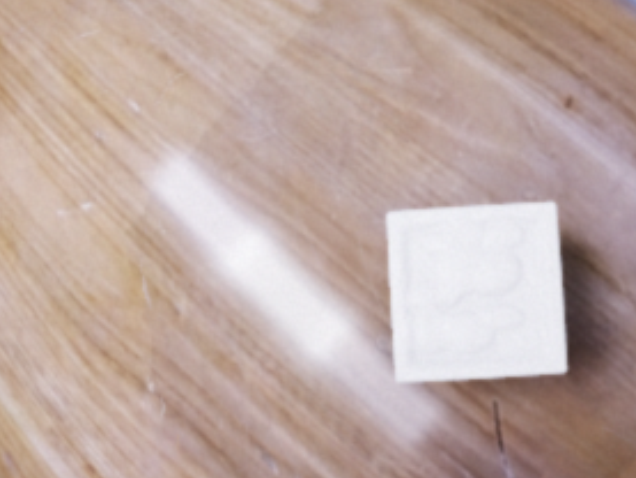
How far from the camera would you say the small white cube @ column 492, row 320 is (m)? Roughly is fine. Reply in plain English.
The small white cube @ column 492, row 320 sits 0.17 m from the camera.
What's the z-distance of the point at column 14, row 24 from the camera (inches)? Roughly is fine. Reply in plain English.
The point at column 14, row 24 has a depth from the camera of 13 in.
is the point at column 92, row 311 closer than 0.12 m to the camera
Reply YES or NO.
NO
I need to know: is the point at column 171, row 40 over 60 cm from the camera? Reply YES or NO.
NO
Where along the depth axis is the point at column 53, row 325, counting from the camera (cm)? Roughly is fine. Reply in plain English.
The z-distance from the camera to the point at column 53, row 325 is 28 cm.
